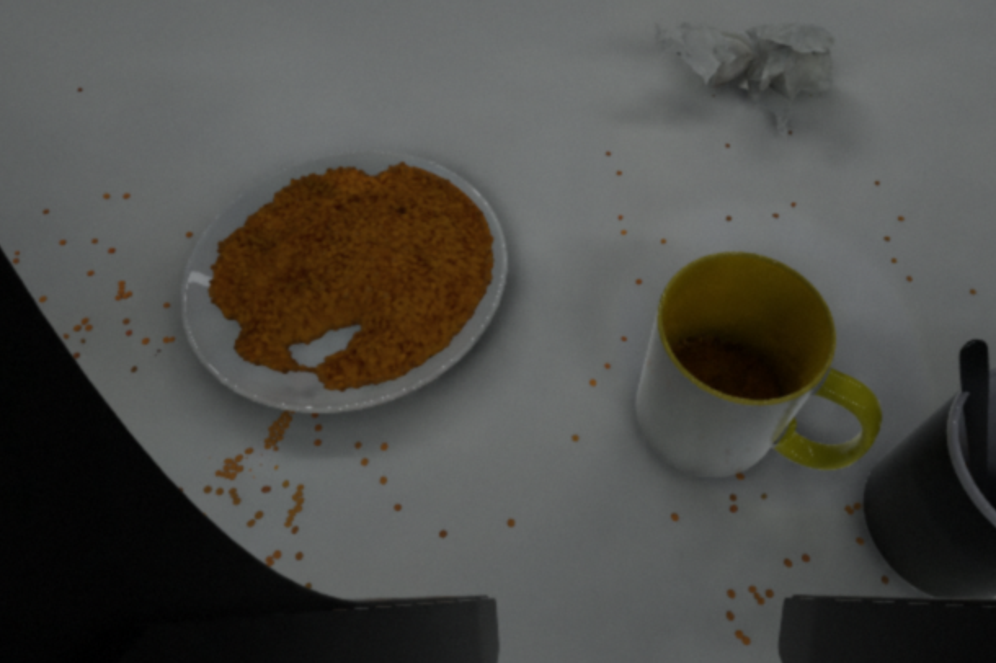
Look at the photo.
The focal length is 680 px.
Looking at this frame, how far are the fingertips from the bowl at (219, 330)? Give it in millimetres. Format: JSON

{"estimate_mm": 356}

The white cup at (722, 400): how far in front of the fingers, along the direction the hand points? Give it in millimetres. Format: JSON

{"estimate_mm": 173}

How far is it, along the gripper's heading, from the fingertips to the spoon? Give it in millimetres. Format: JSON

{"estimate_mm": 179}

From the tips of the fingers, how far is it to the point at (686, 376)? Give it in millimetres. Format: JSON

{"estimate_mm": 185}

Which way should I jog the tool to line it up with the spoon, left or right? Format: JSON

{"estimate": "right"}

